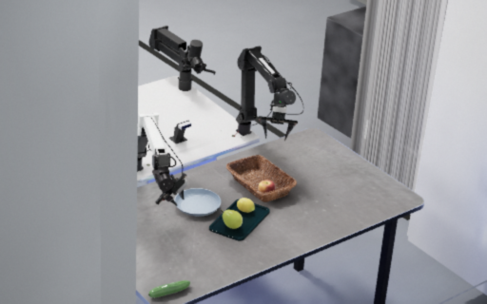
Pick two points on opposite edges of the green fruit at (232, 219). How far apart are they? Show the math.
Physical size ≈ 8.2 cm
Edge pixels: (222, 219), (242, 219)
Size in pixels = 242 - 222 = 20 px
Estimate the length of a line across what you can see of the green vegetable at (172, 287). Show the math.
Physical size ≈ 16.6 cm
Edge pixels: (148, 294), (190, 283)
Size in pixels = sqrt((190 - 148)^2 + (294 - 283)^2) = 43 px
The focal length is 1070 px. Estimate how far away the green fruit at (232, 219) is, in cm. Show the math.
Depth = focal length * physical size / size in pixels = 1070 * 8.2 / 20 = 438.7 cm
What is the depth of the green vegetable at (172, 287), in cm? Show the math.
Depth = focal length * physical size / size in pixels = 1070 * 16.6 / 43 = 413.1 cm
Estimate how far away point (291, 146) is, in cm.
498.6
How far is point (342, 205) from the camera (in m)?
4.577
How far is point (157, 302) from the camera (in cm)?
395.3
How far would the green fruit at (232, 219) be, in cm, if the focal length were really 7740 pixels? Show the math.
Depth = focal length * physical size / size in pixels = 7740 * 8.2 / 20 = 3173.4 cm
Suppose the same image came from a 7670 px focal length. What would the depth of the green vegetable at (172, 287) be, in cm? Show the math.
Depth = focal length * physical size / size in pixels = 7670 * 16.6 / 43 = 2961.0 cm
